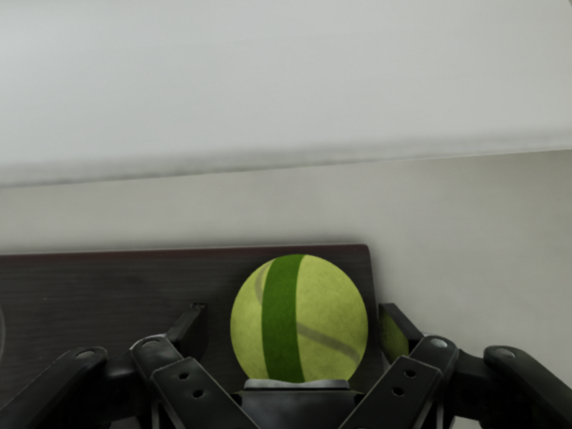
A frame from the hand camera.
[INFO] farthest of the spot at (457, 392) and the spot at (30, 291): The spot at (30, 291).
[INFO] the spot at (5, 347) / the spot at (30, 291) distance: 30 millimetres.
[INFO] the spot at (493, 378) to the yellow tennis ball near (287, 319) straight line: 68 millimetres.
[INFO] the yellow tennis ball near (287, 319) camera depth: 113 millimetres.
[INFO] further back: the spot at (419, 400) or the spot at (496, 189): The spot at (496, 189).
